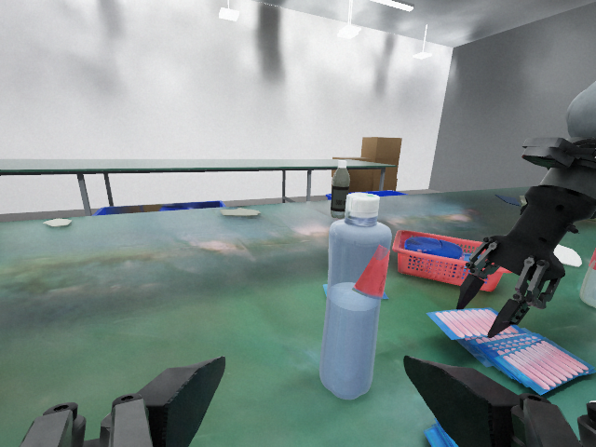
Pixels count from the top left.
Q: Determine whether the red plastic basket @ 405,255 is positioned at a distance of less than 100 cm from the camera. Write 1 for yes and 0 for no.
A: 1
Q: Give the range difference of pixel 570,260 relative to pixel 462,407. A rough figure will do. Reply in plain English.
A: Along the optical axis, pixel 570,260 is offset behind pixel 462,407 by 60 cm.
Q: what's the real distance the red plastic basket @ 405,255 to the translucent bottle @ 345,307
A rough figure will do. Reply in plain English.
A: Taking depth into account, the red plastic basket @ 405,255 and the translucent bottle @ 345,307 are 37 cm apart.
Q: Depth order question: does the translucent bottle @ 345,307 come after pixel 510,357 going away from the camera? Write 1 for yes and 0 for no.
A: 0
Q: Please compute the straight-line distance between pixel 370,219 and pixel 171,388. A rough figure will do. Reply in plain English.
A: The 3D distance between pixel 370,219 and pixel 171,388 comes to 21 cm.
Q: How far off is pixel 370,219 from whoever took this picture? A rough figure will do. Reply in plain English.
A: The camera is separated from pixel 370,219 by 25 cm.
Q: Checking: how far is pixel 586,114 from my camera right now? A rough figure will do. Reply in plain English.
A: The depth at pixel 586,114 is 31 cm.
Q: Is pixel 171,388 nearer to the point the photo was taken from than pixel 571,249? Write 1 for yes and 0 for no.
A: 1
